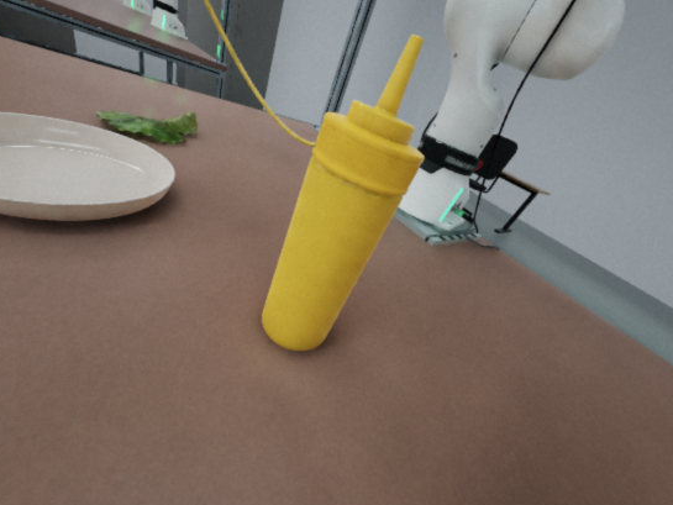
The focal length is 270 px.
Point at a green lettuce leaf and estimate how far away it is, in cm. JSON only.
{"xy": [167, 127], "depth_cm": 47.0}
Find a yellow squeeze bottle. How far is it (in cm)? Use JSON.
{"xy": [336, 240], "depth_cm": 15.8}
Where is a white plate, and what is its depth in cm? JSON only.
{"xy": [6, 153], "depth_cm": 27.9}
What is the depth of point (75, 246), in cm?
22.6
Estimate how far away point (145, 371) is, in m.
0.171
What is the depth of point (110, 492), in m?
0.126
